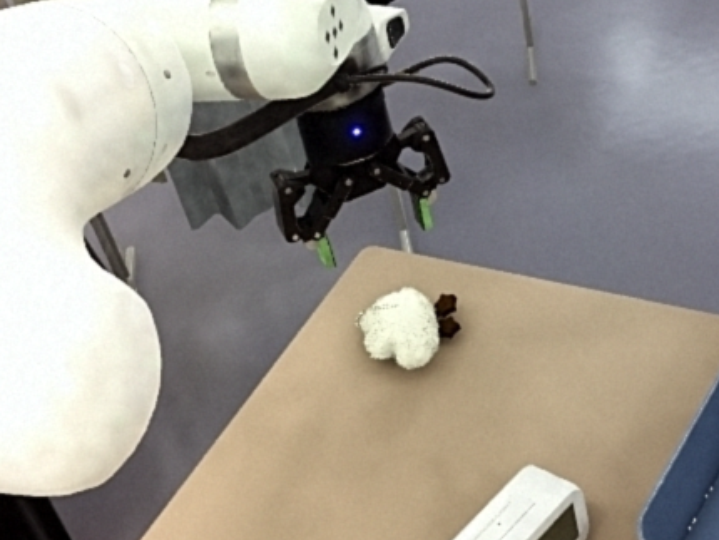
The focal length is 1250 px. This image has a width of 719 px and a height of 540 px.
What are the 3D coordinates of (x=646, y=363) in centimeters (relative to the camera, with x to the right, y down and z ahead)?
(25.6, 8.4, 110.4)

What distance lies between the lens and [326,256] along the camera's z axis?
1.093 meters

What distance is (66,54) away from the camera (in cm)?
59.3

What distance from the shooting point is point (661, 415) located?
1055mm

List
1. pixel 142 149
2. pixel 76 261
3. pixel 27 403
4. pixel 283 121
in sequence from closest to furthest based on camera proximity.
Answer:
pixel 27 403 < pixel 76 261 < pixel 142 149 < pixel 283 121

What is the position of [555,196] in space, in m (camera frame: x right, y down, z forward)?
(0.436, -0.164, 2.759)

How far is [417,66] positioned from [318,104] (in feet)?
0.351

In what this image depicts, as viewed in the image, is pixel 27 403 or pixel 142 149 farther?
pixel 142 149

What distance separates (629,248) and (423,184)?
157.7cm

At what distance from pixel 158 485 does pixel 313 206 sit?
141.4cm

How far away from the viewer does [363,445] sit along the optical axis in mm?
1106

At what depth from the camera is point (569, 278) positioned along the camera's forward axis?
254.7 centimetres

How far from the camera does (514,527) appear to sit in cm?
91.8

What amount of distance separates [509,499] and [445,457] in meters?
0.141

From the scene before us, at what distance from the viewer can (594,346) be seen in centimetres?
113.3

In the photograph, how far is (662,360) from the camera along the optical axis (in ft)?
3.616

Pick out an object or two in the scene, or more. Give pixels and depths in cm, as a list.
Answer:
- white digital clock (520, 530): 91.3 cm

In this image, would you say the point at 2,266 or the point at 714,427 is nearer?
the point at 2,266
